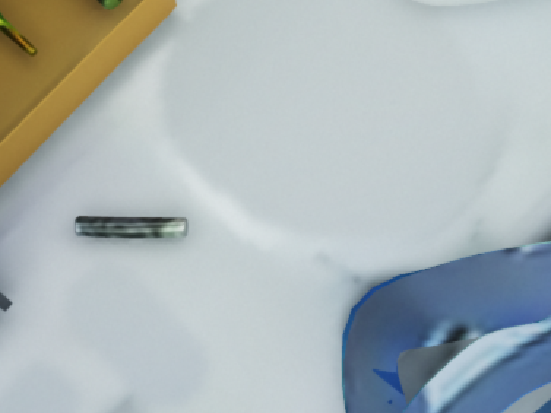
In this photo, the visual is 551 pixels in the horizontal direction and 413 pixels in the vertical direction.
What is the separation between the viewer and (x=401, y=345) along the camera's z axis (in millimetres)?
267

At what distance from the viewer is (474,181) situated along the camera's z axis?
0.288 meters

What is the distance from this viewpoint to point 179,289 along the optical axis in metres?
0.276

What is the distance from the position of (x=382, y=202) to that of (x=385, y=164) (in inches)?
0.56

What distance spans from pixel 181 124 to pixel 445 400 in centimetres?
13.0

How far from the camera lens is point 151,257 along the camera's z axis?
280 mm

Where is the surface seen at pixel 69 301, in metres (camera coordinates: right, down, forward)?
(-0.068, 0.031, 0.275)

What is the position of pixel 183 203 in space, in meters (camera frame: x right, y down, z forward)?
(-0.032, -0.001, 0.287)

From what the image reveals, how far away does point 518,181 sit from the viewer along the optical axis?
288 mm

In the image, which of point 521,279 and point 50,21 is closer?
point 521,279

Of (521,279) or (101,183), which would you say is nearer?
(521,279)

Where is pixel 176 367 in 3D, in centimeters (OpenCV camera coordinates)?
(-3.2, 5.2, 26.7)

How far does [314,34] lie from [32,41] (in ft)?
0.329

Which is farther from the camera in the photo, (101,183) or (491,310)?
(101,183)

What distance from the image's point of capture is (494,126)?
295mm

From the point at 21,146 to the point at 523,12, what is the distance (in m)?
0.188

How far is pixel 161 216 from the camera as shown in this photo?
285mm

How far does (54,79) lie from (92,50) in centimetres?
1.6

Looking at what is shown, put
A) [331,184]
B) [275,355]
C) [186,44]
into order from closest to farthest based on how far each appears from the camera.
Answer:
[275,355] < [331,184] < [186,44]

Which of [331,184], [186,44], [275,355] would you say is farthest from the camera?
[186,44]

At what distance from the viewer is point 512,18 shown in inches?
12.25

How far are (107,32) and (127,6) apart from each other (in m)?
0.012

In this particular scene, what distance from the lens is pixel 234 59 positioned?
30.7 cm
